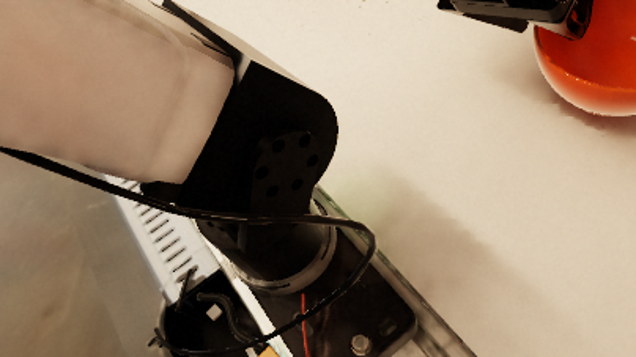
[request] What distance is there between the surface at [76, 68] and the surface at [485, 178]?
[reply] Around 24.0 cm.
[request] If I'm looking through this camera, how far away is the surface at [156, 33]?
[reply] Around 14.1 cm.
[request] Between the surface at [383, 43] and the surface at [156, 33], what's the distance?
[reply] Around 28.6 cm.
